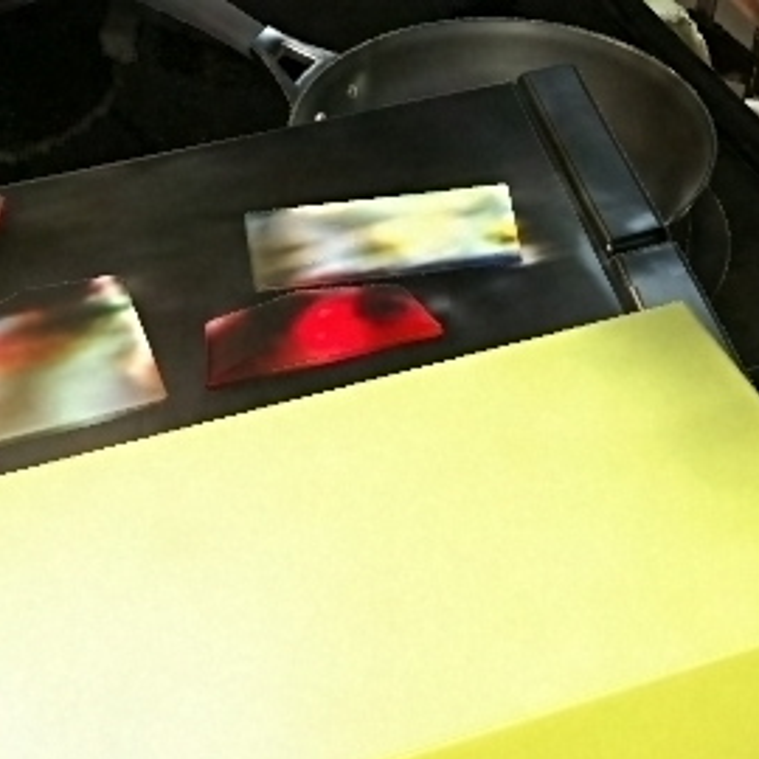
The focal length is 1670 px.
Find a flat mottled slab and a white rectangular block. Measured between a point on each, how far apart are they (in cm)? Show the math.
Flat mottled slab: pixel (99, 361), depth ≈ 42.9 cm
White rectangular block: pixel (411, 234), depth ≈ 46.8 cm
Gap in the image plane ≈ 9.0 cm
Depth gap = 46.8 - 42.9 = 3.9 cm
Distance = √(gap in the image plane² + depth gap²) = √(9.0² + 3.9²) = 9.8 cm
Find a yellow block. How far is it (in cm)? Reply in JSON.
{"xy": [240, 687], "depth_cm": 29.5}
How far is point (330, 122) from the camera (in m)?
0.512
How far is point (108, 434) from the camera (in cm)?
41.7
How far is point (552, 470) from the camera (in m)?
0.332
